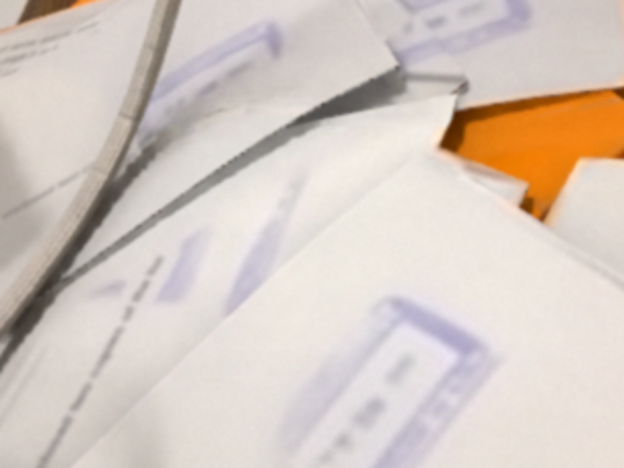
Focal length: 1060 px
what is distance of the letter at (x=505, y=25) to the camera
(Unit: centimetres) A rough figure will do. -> 25 cm.
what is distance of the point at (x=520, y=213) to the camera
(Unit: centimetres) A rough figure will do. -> 21 cm.
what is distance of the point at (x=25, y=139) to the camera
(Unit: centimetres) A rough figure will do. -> 29 cm.
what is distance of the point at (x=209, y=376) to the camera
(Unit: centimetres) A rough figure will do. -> 21 cm.
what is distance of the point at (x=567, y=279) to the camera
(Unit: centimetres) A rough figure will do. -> 19 cm.
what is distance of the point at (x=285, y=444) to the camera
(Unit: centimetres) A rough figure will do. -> 19 cm.
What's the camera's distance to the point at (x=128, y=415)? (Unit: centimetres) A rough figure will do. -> 21 cm.
